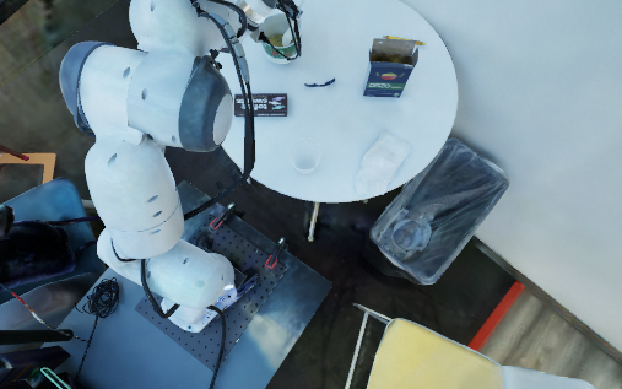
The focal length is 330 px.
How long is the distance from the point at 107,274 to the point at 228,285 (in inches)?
16.42

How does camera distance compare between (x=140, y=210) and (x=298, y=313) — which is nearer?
(x=140, y=210)

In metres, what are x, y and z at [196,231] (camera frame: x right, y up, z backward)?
(-0.359, -0.116, -1.035)

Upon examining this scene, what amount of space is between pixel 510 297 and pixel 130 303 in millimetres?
1874

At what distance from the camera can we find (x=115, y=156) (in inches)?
15.81

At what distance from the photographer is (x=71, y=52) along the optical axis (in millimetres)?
404

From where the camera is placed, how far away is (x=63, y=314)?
4.181ft

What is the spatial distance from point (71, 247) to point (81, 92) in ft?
4.550

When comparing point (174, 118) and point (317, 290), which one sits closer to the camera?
point (174, 118)

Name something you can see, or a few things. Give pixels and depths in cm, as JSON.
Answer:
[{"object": "small clear cup", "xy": [307, 155], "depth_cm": 94.7}, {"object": "white napkin", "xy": [385, 151], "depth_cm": 93.2}, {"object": "open dark blue box", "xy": [382, 64], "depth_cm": 87.8}, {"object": "round container", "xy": [406, 237], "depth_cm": 172.8}]

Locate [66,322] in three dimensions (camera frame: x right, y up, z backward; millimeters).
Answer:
(-723, -378, -952)

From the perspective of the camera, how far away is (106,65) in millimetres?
398

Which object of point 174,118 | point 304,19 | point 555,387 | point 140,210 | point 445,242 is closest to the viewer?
point 174,118

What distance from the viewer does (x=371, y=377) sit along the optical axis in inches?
41.01

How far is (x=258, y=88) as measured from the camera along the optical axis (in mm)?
1019

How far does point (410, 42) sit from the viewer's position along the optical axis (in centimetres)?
87.5

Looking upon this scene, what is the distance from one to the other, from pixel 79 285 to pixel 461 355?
142.5 centimetres

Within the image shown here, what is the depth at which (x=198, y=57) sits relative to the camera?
1.402 ft
